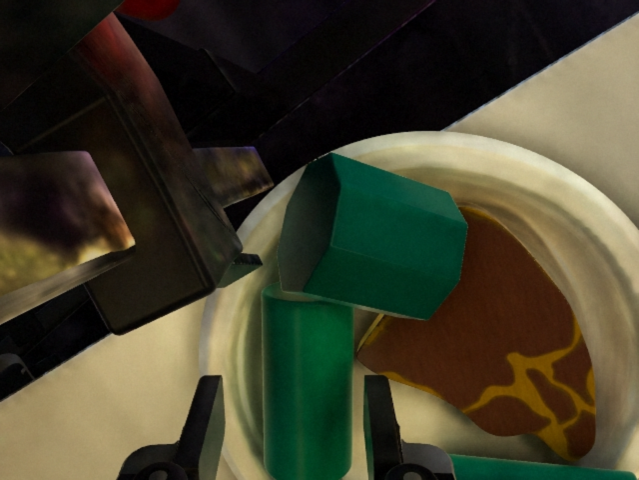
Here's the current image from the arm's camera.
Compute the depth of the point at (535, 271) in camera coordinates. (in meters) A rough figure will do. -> 0.17 m
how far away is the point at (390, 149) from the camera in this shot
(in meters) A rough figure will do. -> 0.17 m
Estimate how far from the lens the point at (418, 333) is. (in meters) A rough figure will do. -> 0.18 m
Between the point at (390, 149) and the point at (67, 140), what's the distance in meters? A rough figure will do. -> 0.10 m
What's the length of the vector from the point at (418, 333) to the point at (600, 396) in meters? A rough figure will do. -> 0.07 m
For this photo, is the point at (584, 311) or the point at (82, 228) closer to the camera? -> the point at (82, 228)
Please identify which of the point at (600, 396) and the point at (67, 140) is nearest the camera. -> the point at (67, 140)
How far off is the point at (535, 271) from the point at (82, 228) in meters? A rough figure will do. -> 0.14 m
